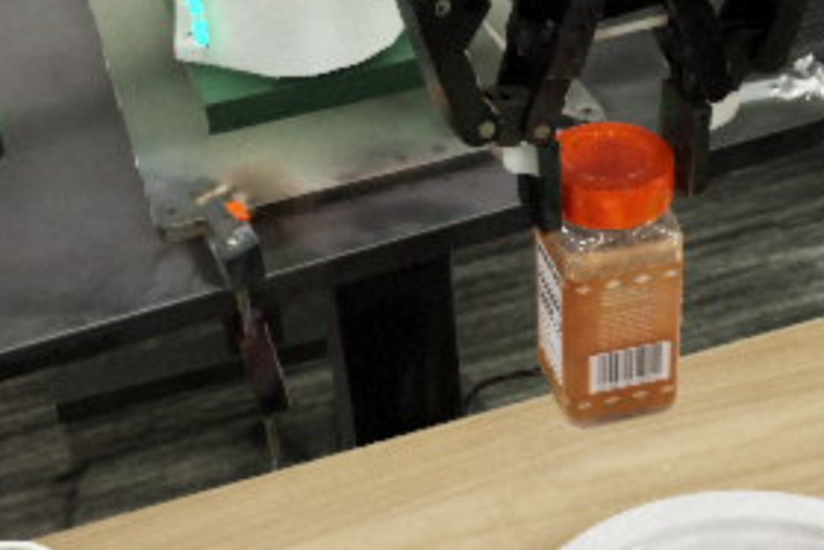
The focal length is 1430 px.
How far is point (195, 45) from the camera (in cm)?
98.4
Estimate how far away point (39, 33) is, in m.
1.135
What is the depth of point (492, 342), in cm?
225.4
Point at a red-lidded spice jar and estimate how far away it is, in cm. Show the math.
Position in the image: (598, 322)
Endpoints: (536, 317), (679, 317)
Size in the image = 679 - 536 = 143 px
Real size ≈ 5.4 cm
Distance = focal length * real size / size in the image = 1430 * 5.4 / 143 = 54.0 cm
